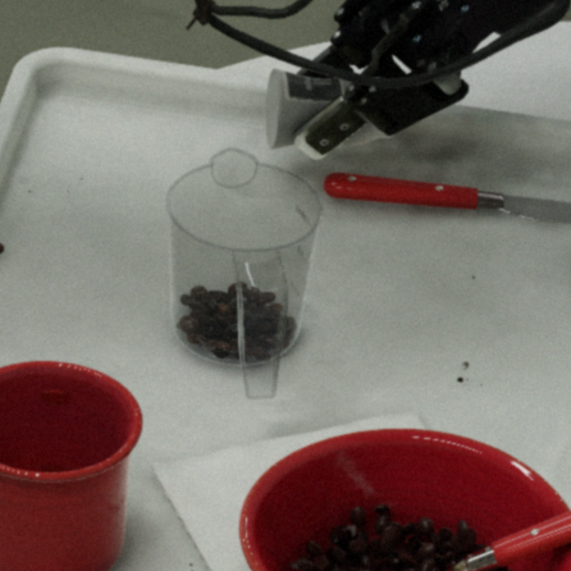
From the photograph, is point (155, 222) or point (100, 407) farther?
point (155, 222)

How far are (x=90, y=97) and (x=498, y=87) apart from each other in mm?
245

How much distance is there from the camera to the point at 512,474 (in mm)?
1820

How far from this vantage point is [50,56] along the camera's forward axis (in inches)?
84.60

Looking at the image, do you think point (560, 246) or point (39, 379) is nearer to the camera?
point (39, 379)

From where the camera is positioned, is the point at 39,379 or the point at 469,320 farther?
the point at 469,320

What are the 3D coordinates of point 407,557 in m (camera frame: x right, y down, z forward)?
(0.059, 0.132, 1.812)

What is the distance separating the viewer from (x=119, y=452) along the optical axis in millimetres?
1774

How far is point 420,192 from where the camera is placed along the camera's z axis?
209.0cm

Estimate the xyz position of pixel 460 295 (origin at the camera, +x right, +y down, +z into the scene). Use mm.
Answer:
(95, 5, 2031)

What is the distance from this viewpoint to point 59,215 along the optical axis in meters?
2.06

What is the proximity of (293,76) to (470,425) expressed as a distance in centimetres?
24.6

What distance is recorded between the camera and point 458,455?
1.83 metres

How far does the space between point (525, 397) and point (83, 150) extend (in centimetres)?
31.6

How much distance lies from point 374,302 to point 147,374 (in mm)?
141

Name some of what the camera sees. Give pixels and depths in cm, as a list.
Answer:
- clear jug (214, 222): 198.7 cm
- red mug (64, 420): 184.3 cm
- red handled spoon (516, 546): 177.7 cm
- red handled knife (425, 193): 209.0 cm

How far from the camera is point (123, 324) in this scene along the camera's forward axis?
198.8 centimetres

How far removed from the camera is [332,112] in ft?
6.73
